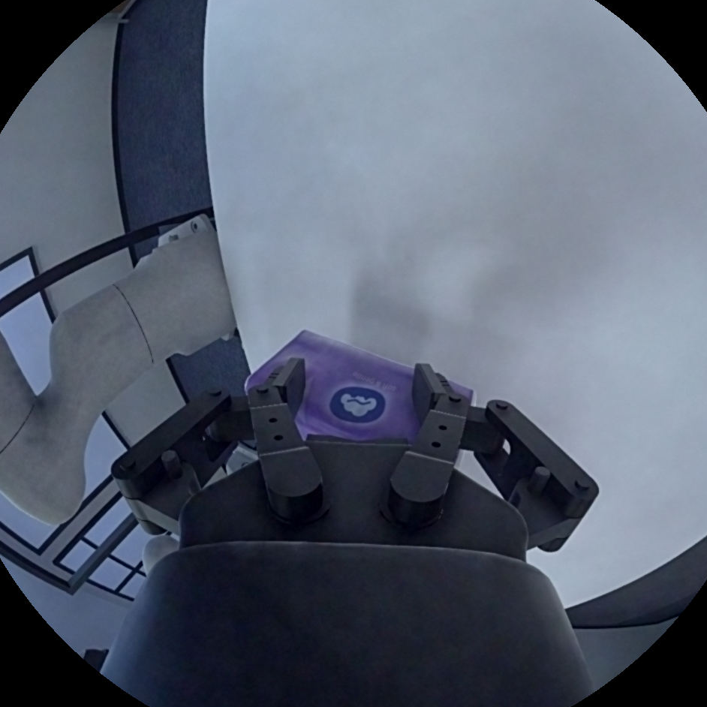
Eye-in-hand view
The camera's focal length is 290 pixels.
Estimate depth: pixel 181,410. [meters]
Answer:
Looks like 0.09 m.
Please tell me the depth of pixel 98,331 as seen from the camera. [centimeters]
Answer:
Looks like 19 cm.
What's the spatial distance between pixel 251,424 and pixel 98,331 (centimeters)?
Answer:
Around 22 cm.
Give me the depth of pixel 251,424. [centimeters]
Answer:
The depth is 11 cm.
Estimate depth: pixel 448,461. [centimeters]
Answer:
Approximately 6 cm.
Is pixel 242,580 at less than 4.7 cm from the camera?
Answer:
Yes.
